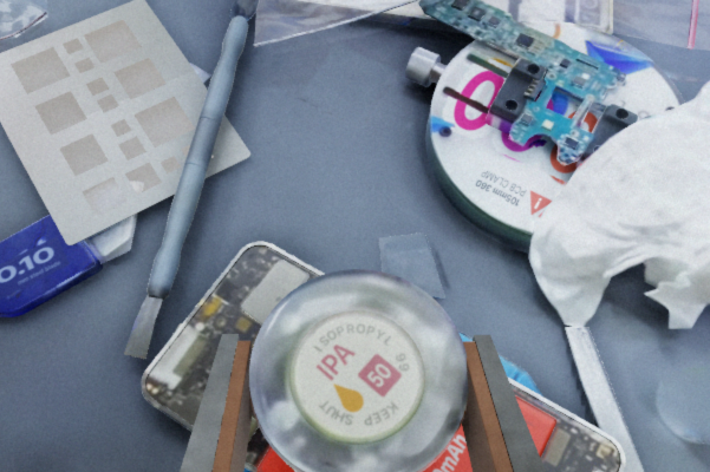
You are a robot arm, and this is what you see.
the blue screen opener at (11, 292) side relative to gripper (left/right):
left
the solder stencil sheet at (104, 74) side-to-side offset from the jaws (mm; use signs: + is right):
-106
the teal circuit board at (492, 32) horizontal side vs hand:
right
remaining TCP advance to the solder stencil sheet at (104, 74) (mm):
164
